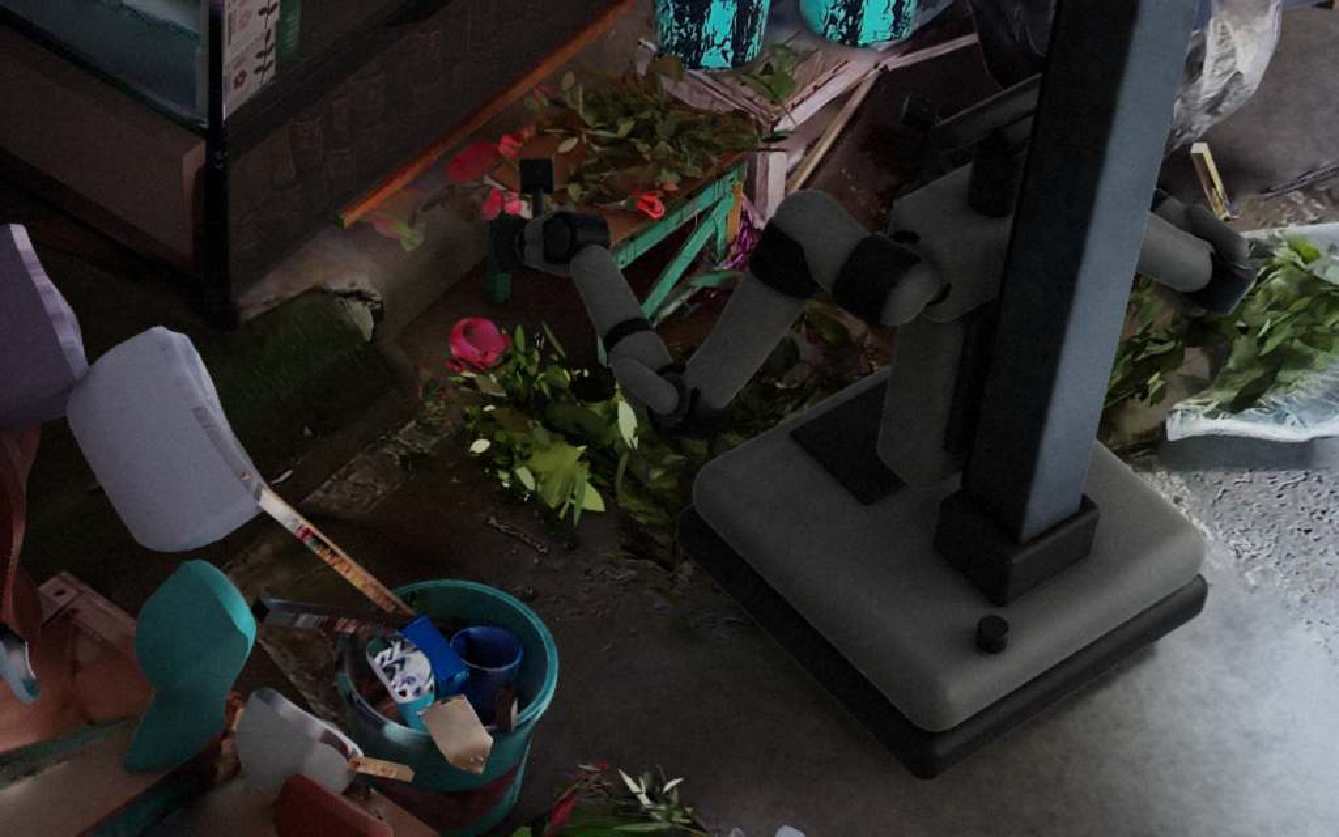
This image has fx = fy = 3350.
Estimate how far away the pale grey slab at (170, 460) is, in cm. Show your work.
Physical size ≈ 23.8 cm
Endpoints: (112, 349), (213, 541)
Size in pixels = √((213 − 112)² + (541 − 349)²) = 217 px
Distance = focal length × physical size ÷ size in pixels = 3350 × 23.8 ÷ 217 = 367.4 cm
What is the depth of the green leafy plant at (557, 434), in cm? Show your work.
Physical size ≈ 19.4 cm
Endpoints: (516, 505), (592, 376)
Size in pixels = √((592 − 516)² + (505 − 376)²) = 150 px
Distance = focal length × physical size ÷ size in pixels = 3350 × 19.4 ÷ 150 = 433.3 cm
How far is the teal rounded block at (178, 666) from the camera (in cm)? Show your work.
Physical size ≈ 11.4 cm
Endpoints: (137, 660), (237, 675)
Size in pixels = √((237 − 137)² + (675 − 660)²) = 101 px
Distance = focal length × physical size ÷ size in pixels = 3350 × 11.4 ÷ 101 = 378.1 cm
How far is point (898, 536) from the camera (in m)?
4.08
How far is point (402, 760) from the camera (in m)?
3.83
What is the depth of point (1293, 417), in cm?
447.0
